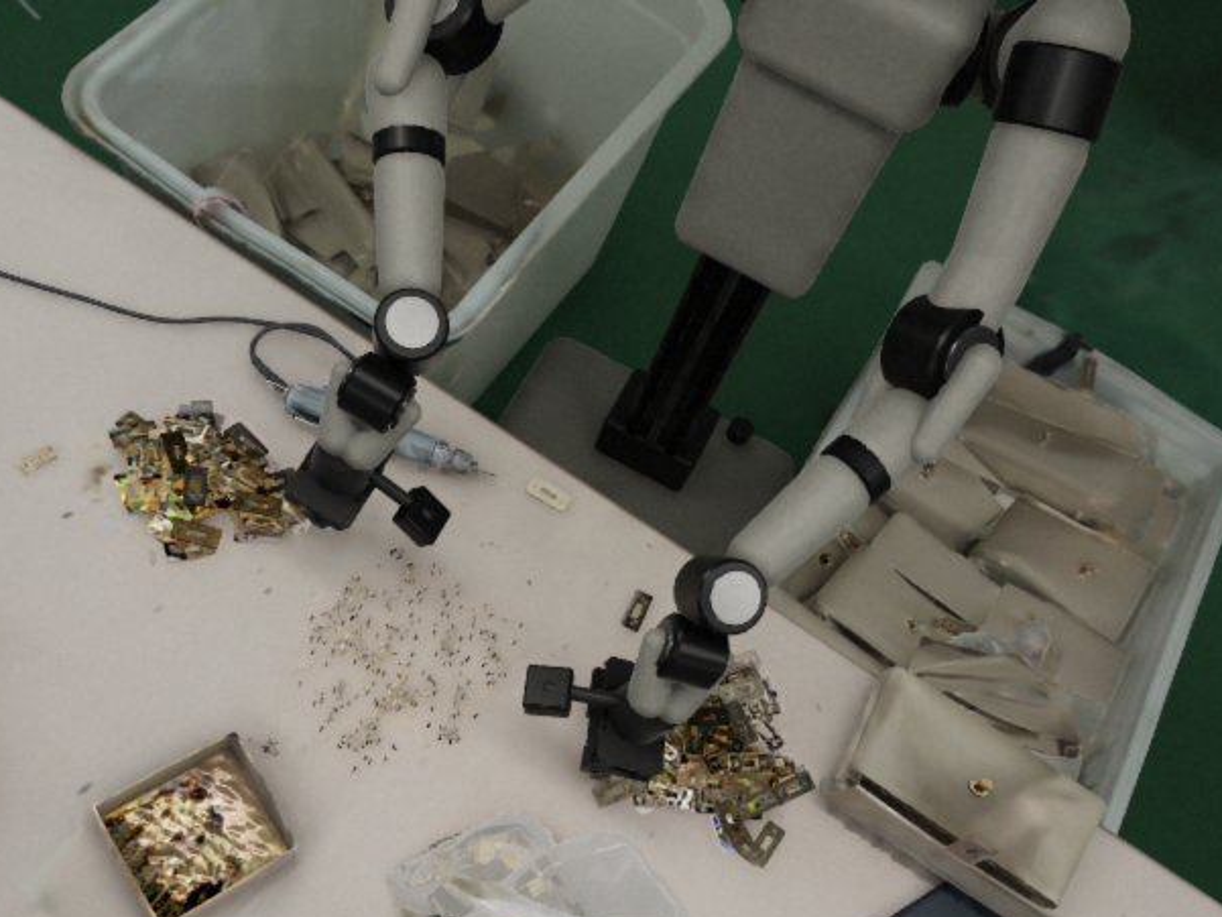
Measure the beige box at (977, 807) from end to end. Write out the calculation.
Actual span ≈ 25.0 cm
Opposite edges: (857, 727), (1075, 873)
Apparent span = √((1075 - 857)² + (873 - 727)²) = 262 px
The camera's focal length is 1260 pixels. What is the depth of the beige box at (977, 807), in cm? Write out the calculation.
Distance = focal length · actual span / apparent span = 1260 · 25.0 / 262 = 120.2 cm
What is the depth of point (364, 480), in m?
1.153
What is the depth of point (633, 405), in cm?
191.6
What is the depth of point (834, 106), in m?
1.192
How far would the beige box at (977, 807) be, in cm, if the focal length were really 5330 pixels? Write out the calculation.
Distance = focal length · actual span / apparent span = 5330 · 25.0 / 262 = 508.6 cm
